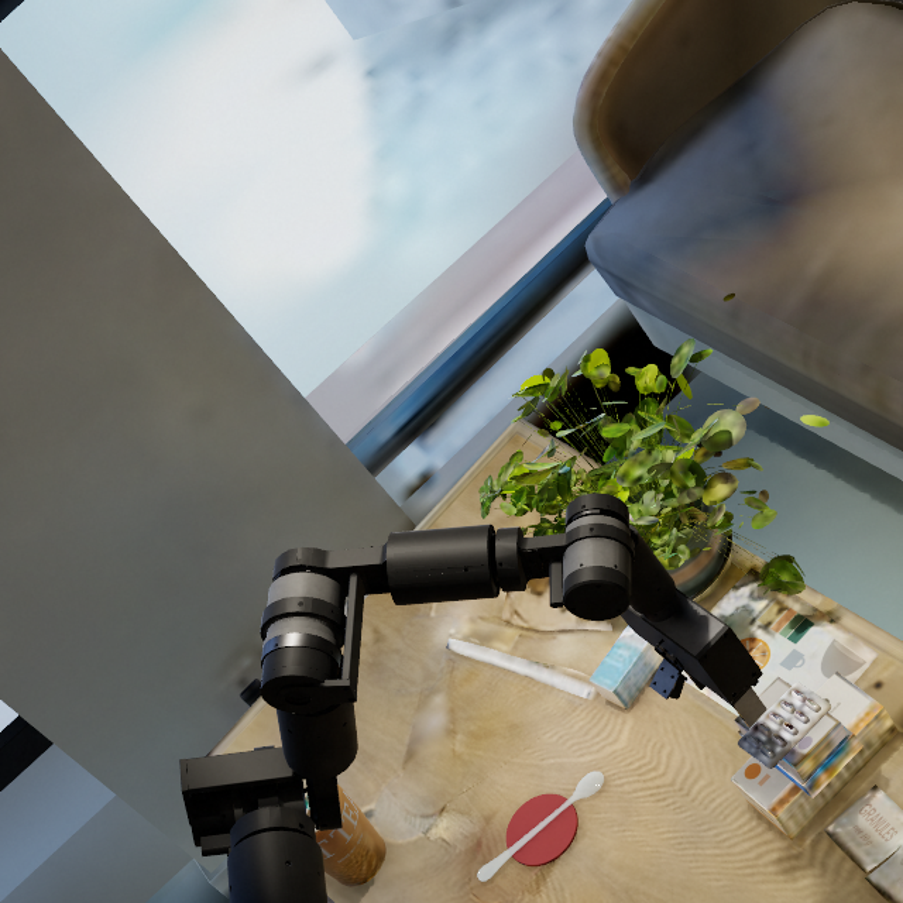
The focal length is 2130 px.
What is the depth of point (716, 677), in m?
1.97
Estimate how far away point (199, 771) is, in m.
2.08
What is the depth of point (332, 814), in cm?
209.9
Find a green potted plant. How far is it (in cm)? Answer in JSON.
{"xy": [677, 514], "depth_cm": 236.5}
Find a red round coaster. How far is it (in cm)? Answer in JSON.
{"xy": [553, 848], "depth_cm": 233.0}
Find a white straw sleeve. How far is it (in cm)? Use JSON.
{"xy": [525, 669], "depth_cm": 250.8}
